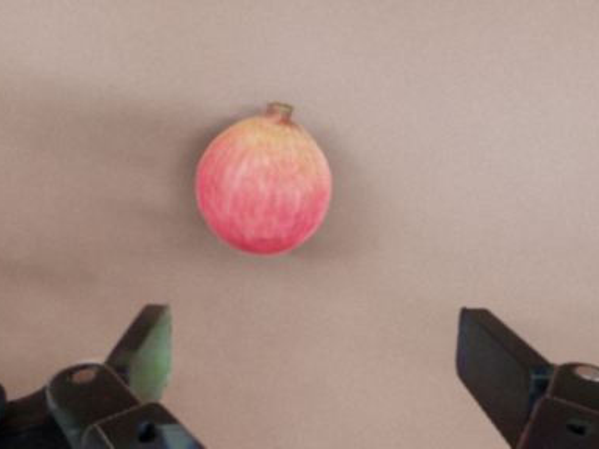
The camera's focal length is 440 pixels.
What's the distance from my viewpoint to the pomegranate near x=256, y=187? Answer in a sentence. That's 21.9 cm.
What's the distance from my viewpoint to the spot at x=543, y=385? Answer in a sentence. That's 9.6 cm.
What's the distance from my viewpoint to the spot at x=390, y=3? Answer in a sentence. That's 27.4 cm.
What's the distance from my viewpoint to the spot at x=368, y=284? Answer in a sentence. That's 31.2 cm.
What's the distance from my viewpoint to the spot at x=588, y=247? Answer in a sentence. That's 31.6 cm.
What's the distance from my viewpoint to the spot at x=435, y=161? Answer in a sentence. That's 29.7 cm.
What depth would a depth sensor at the camera report for the spot at x=50, y=412? Answer in a sentence. The camera is 7.9 cm from the spot at x=50, y=412.
